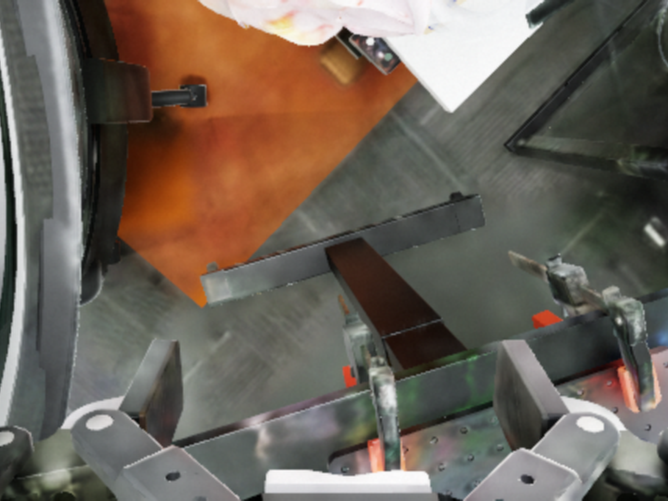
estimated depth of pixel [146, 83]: 34.8 in
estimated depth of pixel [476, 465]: 22.1 in
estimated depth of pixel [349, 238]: 54.3 in
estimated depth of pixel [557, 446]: 5.3 in
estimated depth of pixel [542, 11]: 21.2 in
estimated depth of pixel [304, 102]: 55.5 in
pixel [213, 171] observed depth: 55.7 in
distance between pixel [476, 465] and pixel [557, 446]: 17.9 in
